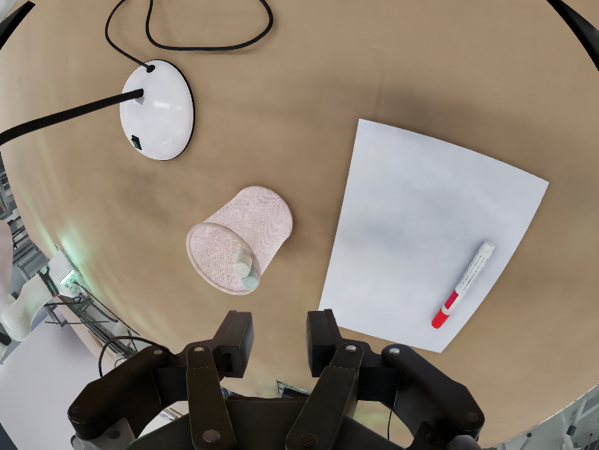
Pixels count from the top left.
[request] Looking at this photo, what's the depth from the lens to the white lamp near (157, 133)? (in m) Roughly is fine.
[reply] 0.29 m
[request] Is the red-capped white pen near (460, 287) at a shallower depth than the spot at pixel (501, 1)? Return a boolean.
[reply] false
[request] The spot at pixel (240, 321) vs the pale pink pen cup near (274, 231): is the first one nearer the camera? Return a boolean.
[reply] true
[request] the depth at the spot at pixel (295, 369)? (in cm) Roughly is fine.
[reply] 52 cm
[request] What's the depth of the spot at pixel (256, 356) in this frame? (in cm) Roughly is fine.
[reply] 54 cm
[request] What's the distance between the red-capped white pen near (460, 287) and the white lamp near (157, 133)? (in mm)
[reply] 408 mm
